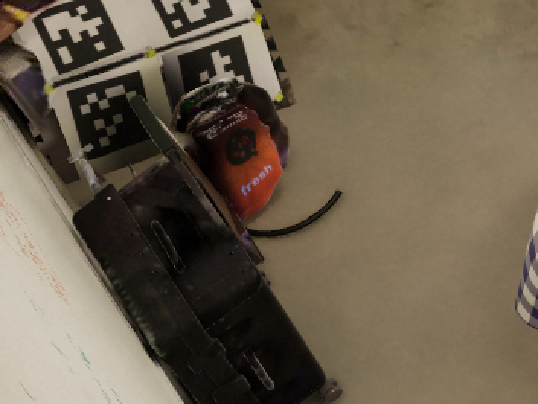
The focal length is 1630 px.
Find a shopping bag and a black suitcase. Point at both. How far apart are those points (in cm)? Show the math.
Shopping bag: pixel (209, 130), depth ≈ 389.4 cm
Black suitcase: pixel (258, 346), depth ≈ 356.9 cm
Difference across the image ≈ 52.8 cm
Depth difference = 389.4 - 356.9 = 32.5 cm
Straight-line distance = √(difference across the image² + depth difference²) = √(52.8² + 32.5²) = 62.0 cm
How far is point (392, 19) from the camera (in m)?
4.394
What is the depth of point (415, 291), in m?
4.002
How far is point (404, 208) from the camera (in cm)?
411.7
